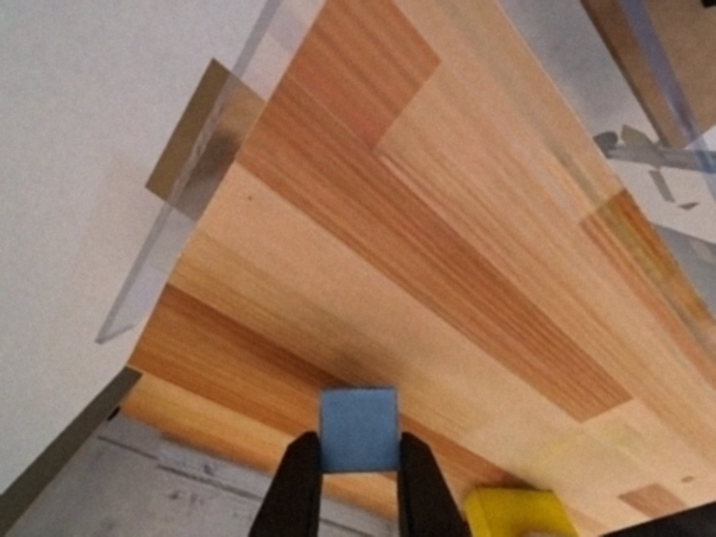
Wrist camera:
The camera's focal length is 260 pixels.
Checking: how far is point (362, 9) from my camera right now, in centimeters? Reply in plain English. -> Estimated at 6.7 centimeters.
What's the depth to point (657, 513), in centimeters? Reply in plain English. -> Approximately 21.0 centimeters.
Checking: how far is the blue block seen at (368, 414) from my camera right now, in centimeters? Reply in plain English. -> 9.8 centimeters or so.
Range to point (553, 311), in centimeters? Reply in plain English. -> Somewhere near 11.4 centimeters.
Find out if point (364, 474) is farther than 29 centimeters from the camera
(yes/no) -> no
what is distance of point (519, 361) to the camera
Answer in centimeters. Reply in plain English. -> Maybe 12.8 centimeters.
